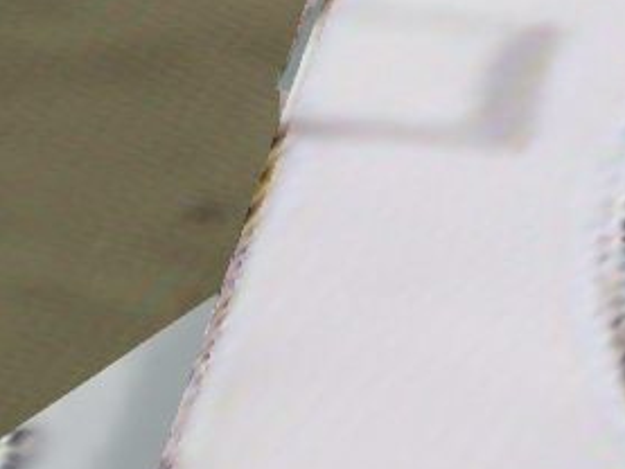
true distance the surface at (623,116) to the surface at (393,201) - 3.4 centimetres.
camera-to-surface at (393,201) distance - 62.0 centimetres.
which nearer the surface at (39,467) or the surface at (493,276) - The surface at (493,276).
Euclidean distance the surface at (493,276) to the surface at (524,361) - 1.8 centimetres.
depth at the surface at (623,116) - 63.8 centimetres.
